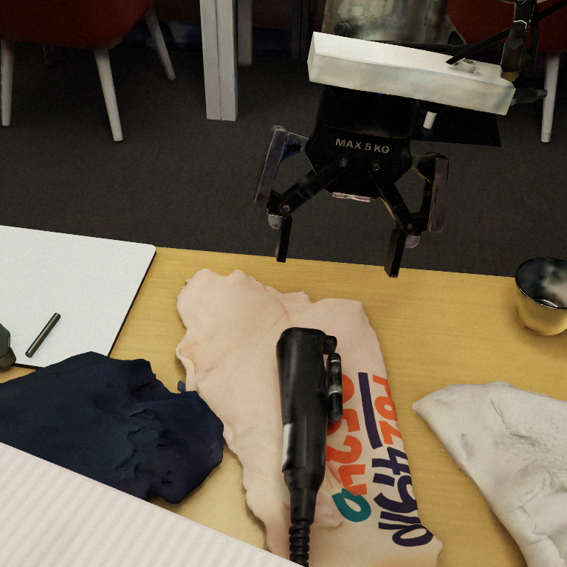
Would the chair at pixel (x=88, y=18) be more than 100 in from the camera in this shot? Yes or no?
=> No
Give the 3D distance separating the point at (x=410, y=155) and the dark grey pin at pixel (x=52, y=322). No need to be exact.
=> About 17 in
Which of the two, the point at (x=332, y=229) or the dark grey pin at pixel (x=52, y=322), is further from the camera?
=> The point at (x=332, y=229)
